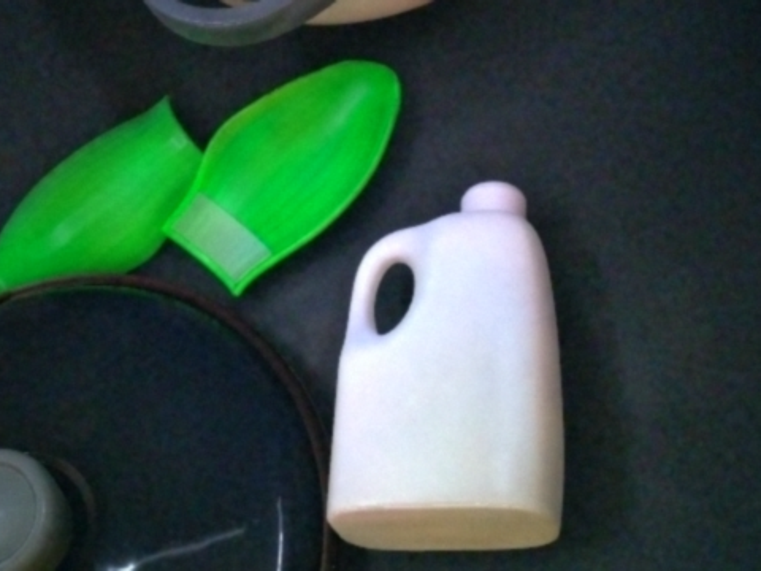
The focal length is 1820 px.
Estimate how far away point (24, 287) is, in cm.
38.4
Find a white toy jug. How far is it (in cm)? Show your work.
Location: (446, 389)
Endpoints: (445, 215), (445, 550)
Size in pixels = 550 - 215 = 335 px
Real size ~ 6.2 cm
Depth = focal length * real size / size in pixels = 1820 * 6.2 / 335 = 33.7 cm
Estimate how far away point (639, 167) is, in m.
0.36
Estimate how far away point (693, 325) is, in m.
0.34
